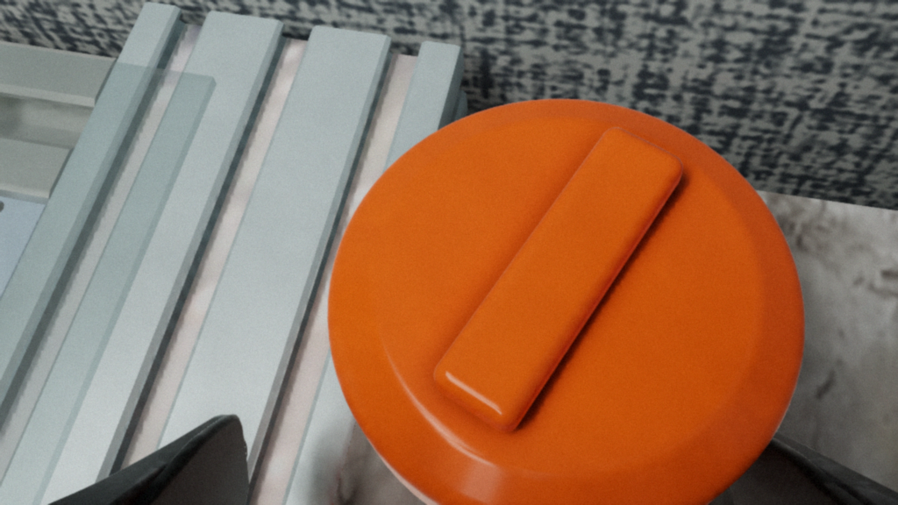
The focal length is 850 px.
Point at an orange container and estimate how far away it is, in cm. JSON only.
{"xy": [653, 345], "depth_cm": 10.7}
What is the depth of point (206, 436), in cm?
13.1
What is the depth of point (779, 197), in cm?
19.5
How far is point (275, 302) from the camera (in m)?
0.191
